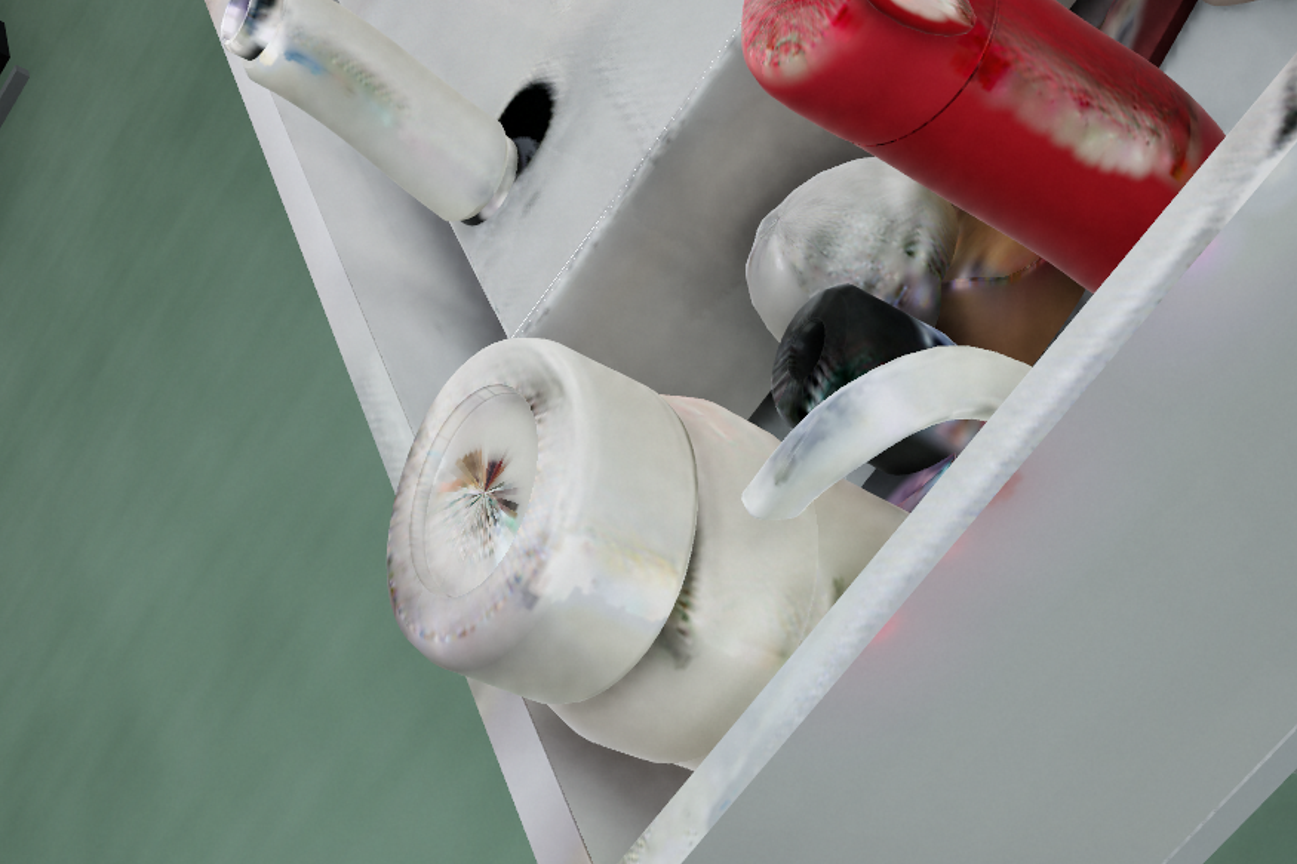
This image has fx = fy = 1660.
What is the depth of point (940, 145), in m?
0.44
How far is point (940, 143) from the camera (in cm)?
43.7
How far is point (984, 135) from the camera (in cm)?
43.7
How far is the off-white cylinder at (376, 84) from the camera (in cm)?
58.9
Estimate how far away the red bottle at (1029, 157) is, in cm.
45.0
